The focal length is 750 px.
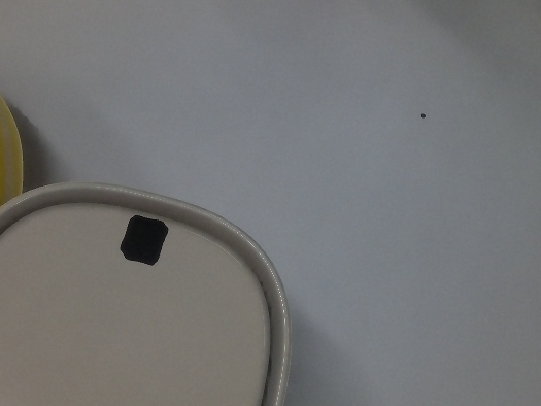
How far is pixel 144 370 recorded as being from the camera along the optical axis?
10.47 inches

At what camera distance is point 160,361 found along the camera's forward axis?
0.879ft

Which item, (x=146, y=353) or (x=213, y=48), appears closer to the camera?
(x=146, y=353)

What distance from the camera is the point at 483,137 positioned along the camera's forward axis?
482mm

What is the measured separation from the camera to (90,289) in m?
0.270

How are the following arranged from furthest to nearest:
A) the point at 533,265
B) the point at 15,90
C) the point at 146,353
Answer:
1. the point at 533,265
2. the point at 15,90
3. the point at 146,353

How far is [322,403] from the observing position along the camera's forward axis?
41.4 cm

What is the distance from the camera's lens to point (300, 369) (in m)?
0.417

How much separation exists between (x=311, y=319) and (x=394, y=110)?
0.145 meters

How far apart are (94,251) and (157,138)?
0.574 feet

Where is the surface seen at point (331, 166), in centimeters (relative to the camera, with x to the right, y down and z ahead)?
(3.7, -2.2, 45.6)

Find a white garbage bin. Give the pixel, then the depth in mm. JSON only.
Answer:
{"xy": [40, 320], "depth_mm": 264}

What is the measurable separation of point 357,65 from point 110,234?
0.253 metres

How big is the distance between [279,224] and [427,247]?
3.57 inches

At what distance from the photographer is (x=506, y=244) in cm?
46.4

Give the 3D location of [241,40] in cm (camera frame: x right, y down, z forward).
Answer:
(-1.8, -10.1, 46.9)

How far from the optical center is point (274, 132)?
456 mm

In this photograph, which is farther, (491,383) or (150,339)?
(491,383)
